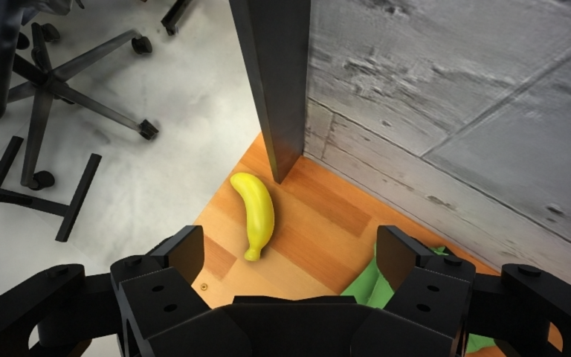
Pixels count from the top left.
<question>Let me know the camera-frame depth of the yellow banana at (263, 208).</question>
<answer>10.2 inches</answer>
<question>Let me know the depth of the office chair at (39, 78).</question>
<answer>33.1 inches</answer>
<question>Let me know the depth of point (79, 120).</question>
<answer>39.3 inches</answer>
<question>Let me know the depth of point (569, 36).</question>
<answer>3.0 inches</answer>
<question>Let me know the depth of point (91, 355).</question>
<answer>31.2 inches</answer>
